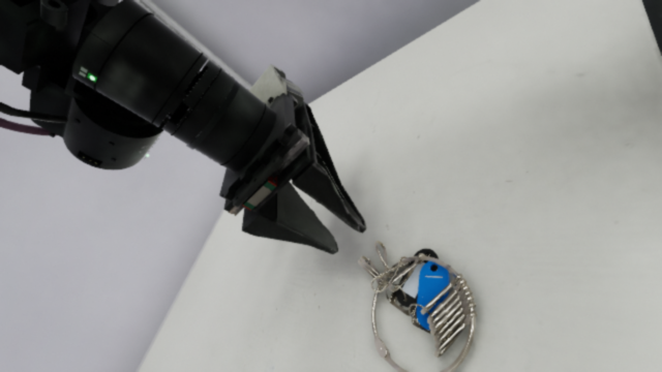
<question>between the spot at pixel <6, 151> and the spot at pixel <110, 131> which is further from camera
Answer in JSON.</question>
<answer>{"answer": "spot at pixel <6, 151>"}</answer>
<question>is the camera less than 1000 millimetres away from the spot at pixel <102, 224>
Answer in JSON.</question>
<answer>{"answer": true}</answer>
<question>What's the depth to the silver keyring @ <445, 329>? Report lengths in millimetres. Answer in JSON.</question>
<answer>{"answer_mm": 181}</answer>
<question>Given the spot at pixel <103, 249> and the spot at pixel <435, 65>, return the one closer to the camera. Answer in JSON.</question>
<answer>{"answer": "spot at pixel <435, 65>"}</answer>
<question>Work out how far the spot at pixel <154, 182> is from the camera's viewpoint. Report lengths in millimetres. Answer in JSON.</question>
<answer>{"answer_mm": 611}</answer>
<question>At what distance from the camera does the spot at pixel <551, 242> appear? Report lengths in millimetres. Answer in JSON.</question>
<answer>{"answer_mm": 177}</answer>
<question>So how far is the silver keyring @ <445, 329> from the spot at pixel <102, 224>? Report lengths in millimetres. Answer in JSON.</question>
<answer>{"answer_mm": 626}</answer>
